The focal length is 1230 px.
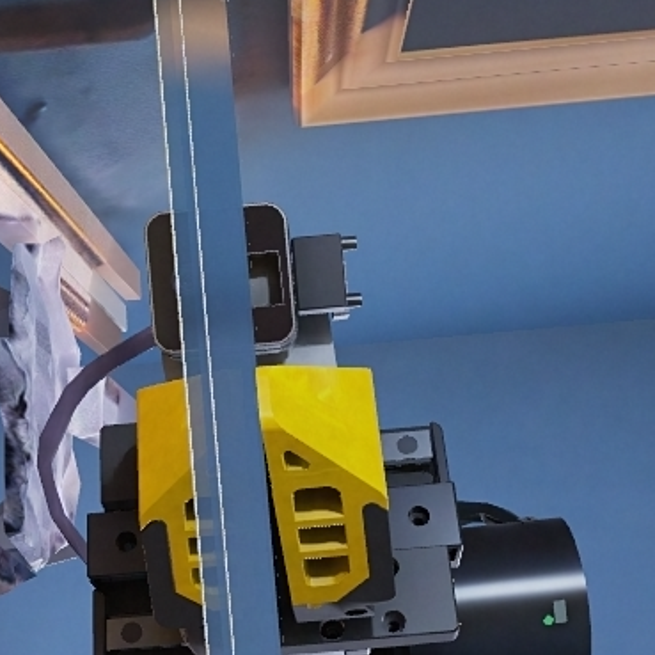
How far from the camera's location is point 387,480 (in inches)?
13.83

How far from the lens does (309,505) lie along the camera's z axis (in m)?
0.278

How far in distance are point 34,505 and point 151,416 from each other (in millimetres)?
663

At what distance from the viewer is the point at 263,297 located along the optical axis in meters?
0.362

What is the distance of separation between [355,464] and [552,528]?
0.526 feet

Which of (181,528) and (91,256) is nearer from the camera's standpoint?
(181,528)

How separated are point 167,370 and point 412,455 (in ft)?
0.264

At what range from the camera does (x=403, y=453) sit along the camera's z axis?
0.349m

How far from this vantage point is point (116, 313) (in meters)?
1.760

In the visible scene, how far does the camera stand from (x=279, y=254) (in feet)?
1.154

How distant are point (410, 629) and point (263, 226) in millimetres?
120

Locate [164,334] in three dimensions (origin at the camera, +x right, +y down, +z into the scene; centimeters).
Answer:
(-4.6, 0.2, 34.9)

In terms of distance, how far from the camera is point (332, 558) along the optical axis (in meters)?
0.295

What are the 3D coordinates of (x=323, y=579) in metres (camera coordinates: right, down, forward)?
(-0.001, 0.061, 0.292)

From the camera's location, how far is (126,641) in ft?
1.056

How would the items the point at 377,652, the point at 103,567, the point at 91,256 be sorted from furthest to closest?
the point at 91,256 > the point at 377,652 > the point at 103,567
